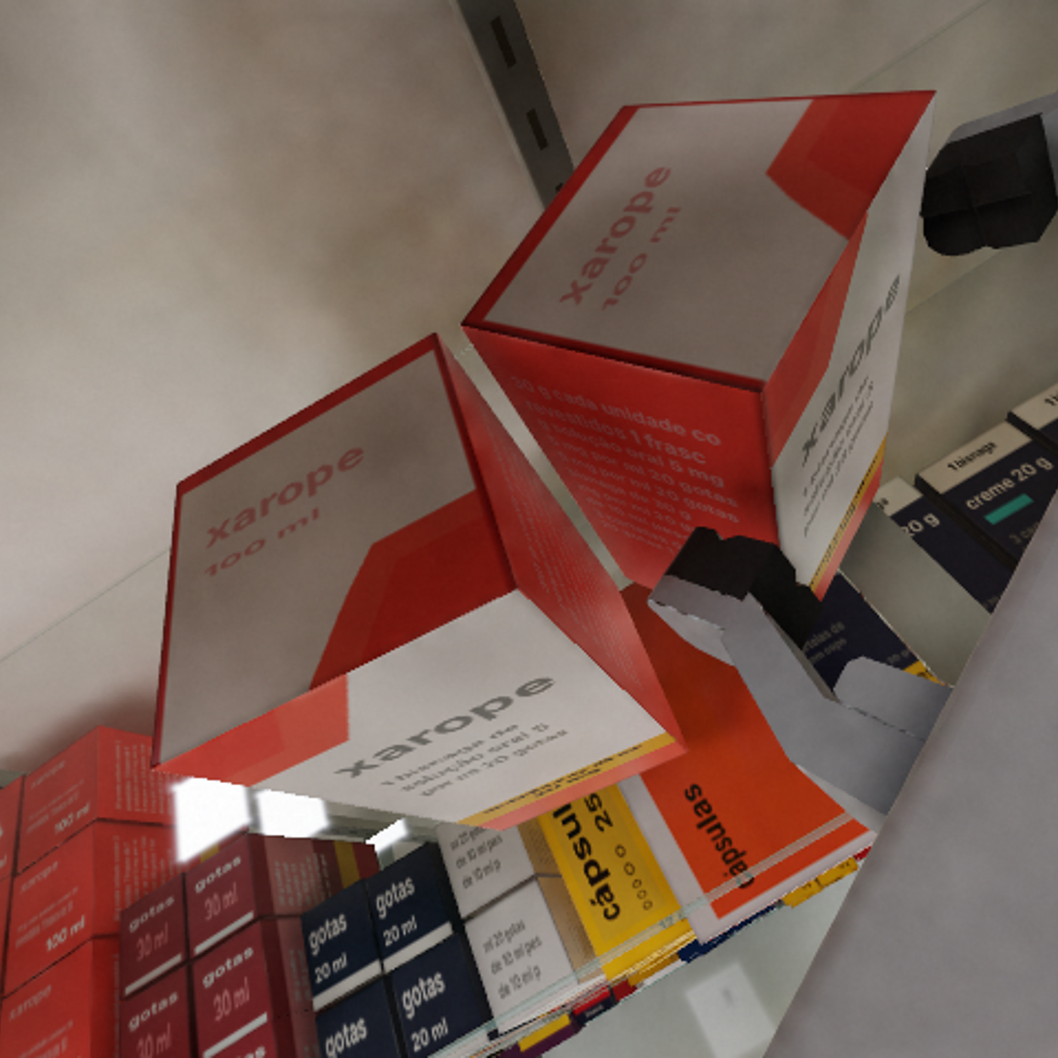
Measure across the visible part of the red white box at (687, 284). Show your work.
Physical size: about 12.0 cm
Opposite edges: (643, 586), (715, 101)
Size in pixels = sqrt((715 - 643)^2 + (586 - 101)^2) = 490 px
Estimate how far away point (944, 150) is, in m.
0.111
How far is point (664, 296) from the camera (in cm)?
9.4
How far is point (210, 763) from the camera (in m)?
0.090
